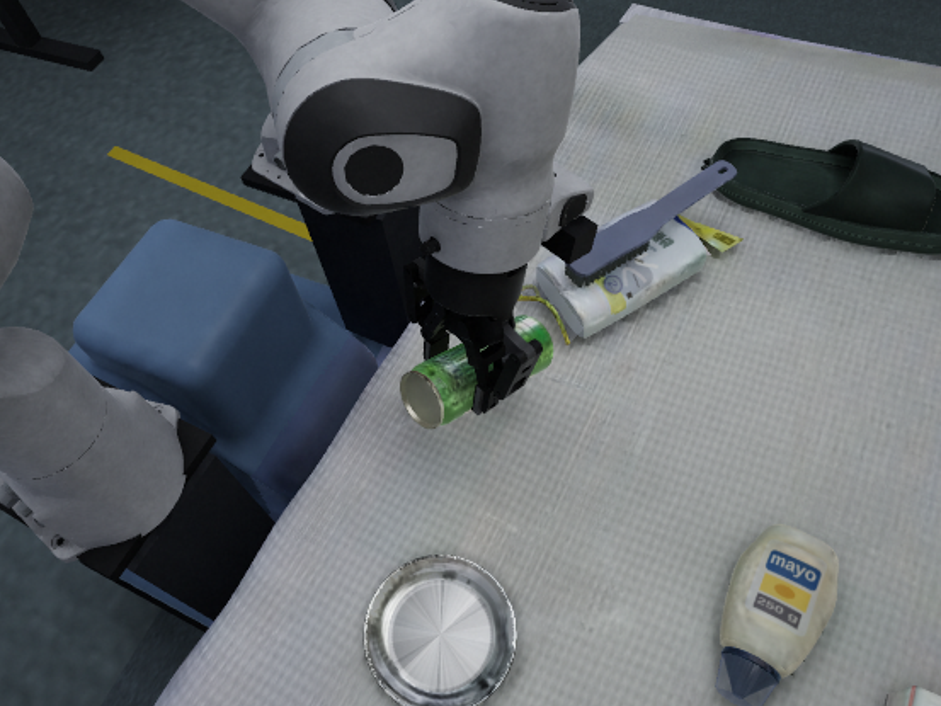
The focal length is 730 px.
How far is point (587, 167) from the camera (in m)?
0.928
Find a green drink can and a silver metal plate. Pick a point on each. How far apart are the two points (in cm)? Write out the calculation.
Green drink can: at (439, 385), depth ≈ 60.2 cm
Silver metal plate: at (431, 650), depth ≈ 64.9 cm
Difference across the image ≈ 23.7 cm
Depth difference = 64.9 − 60.2 = 4.7 cm
Straight-line distance = √(difference across the image² + depth difference²) = √(23.7² + 4.7²) = 24.2 cm
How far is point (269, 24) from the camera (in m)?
0.450
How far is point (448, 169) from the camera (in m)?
0.410
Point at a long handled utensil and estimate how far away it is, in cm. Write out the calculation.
Pixel: (589, 269)
Edges: (567, 275), (736, 171)
Apparent size = √((736 − 567)² + (275 − 171)²) = 198 px
True size ≈ 21.1 cm
Distance = focal length × true size / apparent size = 730 × 21.1 / 198 = 77.8 cm
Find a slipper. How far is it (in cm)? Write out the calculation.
Pixel: (851, 208)
Edges: (820, 234), (852, 139)
Apparent size = √((852 − 820)² + (234 − 139)²) = 100 px
True size ≈ 10.9 cm
Distance = focal length × true size / apparent size = 730 × 10.9 / 100 = 79.6 cm
